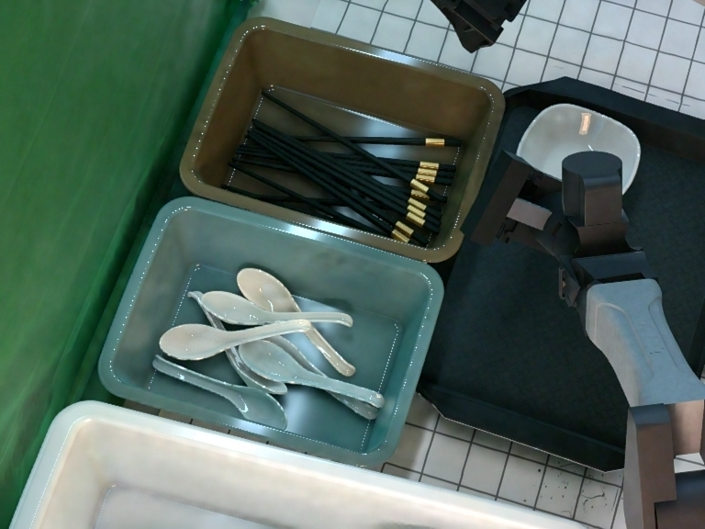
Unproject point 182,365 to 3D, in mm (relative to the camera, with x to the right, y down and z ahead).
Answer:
(-177, 105, 1729)

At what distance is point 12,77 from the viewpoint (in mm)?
1263

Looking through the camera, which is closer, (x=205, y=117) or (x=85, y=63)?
(x=85, y=63)

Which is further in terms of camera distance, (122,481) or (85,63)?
(122,481)

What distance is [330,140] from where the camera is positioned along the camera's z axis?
184.4 centimetres

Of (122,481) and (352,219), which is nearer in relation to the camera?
(122,481)

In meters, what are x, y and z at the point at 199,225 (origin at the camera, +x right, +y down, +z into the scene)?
(-0.159, -0.041, 1.727)

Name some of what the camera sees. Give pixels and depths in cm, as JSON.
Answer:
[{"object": "black chopstick", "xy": [332, 174], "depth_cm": 181.8}, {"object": "white spoon", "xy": [255, 352], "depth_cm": 172.2}]

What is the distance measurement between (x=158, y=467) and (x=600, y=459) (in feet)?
1.448

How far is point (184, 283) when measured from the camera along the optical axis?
1.767m

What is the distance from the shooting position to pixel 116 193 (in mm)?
1669

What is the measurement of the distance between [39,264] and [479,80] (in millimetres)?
553

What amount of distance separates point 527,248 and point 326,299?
0.227 metres

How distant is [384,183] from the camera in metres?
1.829

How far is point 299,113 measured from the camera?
1.851 m

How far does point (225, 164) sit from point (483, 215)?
34.2cm

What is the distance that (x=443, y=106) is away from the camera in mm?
1822

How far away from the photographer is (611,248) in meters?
1.564
